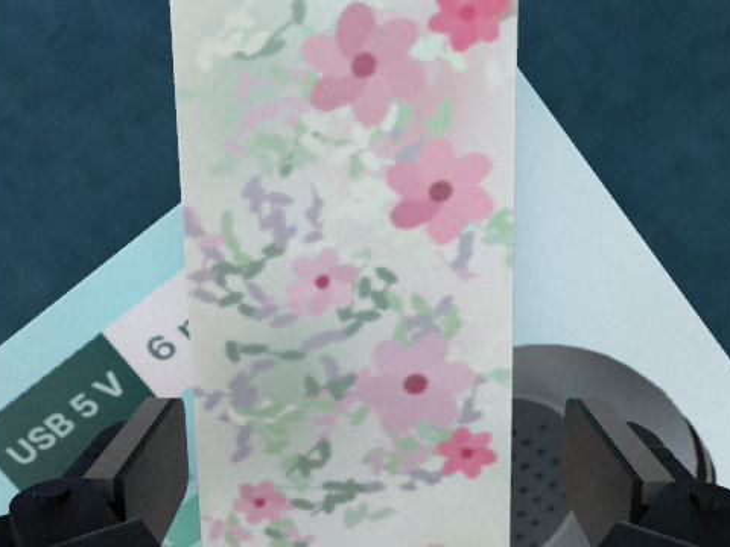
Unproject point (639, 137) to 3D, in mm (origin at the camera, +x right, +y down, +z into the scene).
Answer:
(93, -46, 245)

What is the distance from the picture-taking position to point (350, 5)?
0.121m

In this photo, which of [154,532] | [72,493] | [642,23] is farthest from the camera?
[642,23]

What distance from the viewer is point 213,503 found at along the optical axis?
139mm

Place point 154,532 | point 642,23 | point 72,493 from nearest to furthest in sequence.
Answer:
point 72,493 → point 154,532 → point 642,23

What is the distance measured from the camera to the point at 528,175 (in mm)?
159

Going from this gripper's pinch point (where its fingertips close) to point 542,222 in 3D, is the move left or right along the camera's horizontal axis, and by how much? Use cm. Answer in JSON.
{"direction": "right", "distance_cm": 3.8}

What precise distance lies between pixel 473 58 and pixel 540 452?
0.096 meters

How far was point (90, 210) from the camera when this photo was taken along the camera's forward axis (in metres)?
0.252

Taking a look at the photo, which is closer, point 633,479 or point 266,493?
point 633,479

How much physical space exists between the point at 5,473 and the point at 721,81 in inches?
9.71

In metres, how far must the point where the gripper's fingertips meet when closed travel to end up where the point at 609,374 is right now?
0.058

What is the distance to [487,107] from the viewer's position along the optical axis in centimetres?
12.4

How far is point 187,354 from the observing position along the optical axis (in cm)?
16.8

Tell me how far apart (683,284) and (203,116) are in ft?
0.636

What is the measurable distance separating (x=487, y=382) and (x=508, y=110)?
0.163 feet

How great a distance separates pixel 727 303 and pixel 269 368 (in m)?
0.190

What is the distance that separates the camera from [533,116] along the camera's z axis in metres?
0.157

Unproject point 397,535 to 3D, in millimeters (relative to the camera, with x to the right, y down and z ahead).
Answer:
(6, 51, 140)

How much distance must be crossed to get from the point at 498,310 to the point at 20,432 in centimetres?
12.1

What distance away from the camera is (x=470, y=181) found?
0.415 ft

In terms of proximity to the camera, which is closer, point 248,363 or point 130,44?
point 248,363

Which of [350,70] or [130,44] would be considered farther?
[130,44]

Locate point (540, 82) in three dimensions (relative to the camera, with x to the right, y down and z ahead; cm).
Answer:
(5.9, -6.4, 24.2)

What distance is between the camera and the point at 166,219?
162 millimetres

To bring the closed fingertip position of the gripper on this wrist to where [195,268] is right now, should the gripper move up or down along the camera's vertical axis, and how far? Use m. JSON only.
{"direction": "up", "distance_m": 0.035}

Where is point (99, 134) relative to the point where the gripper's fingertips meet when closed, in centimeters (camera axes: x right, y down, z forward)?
(-9.5, -8.3, 9.4)
